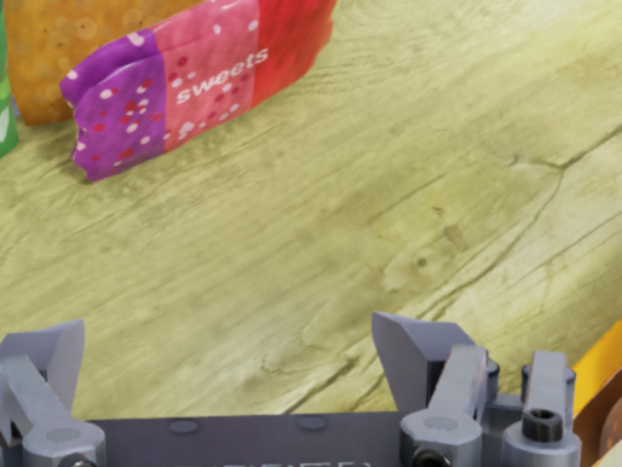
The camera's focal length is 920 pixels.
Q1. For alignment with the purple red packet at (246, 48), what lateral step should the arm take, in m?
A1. 0.017m to the right to line up with the purple red packet at (246, 48).

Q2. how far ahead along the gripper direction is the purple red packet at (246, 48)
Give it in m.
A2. Estimated 0.235m.

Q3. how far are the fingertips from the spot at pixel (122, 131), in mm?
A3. roughly 227mm

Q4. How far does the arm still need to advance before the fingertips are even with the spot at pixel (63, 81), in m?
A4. 0.198m or so.

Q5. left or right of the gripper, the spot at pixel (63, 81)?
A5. Left for the spot at pixel (63, 81).

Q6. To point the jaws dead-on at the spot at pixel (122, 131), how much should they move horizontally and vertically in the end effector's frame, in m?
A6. Aligning the claw with the spot at pixel (122, 131) in gripper coordinates takes 0.043m to the left and 0.026m up.

